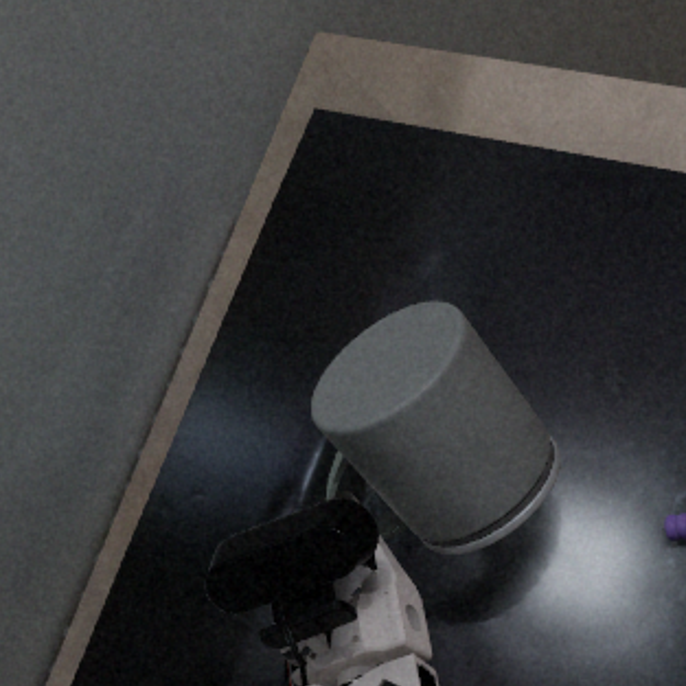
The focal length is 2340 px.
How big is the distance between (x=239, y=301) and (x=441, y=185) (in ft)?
0.460

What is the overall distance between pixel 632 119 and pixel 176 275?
0.927 feet

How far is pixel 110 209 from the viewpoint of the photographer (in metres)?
1.331

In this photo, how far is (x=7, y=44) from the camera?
123.5 cm

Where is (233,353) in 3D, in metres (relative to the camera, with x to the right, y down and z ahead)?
(-0.065, 0.007, 1.393)

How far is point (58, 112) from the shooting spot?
1.278 m

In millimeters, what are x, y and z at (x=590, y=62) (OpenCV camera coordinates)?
(188, -213, 1792)

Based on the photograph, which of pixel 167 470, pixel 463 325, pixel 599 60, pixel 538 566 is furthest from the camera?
pixel 599 60

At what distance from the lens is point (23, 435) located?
1300mm

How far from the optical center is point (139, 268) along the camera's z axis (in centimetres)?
136.3

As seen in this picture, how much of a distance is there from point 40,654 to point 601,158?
1.409ft

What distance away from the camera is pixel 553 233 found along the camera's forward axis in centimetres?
133.0

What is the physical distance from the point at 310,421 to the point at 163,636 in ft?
0.490

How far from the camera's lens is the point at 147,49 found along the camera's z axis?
4.379ft

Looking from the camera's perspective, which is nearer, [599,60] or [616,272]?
[616,272]

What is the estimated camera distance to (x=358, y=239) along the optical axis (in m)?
1.388

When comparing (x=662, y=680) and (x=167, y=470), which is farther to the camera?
(x=167, y=470)
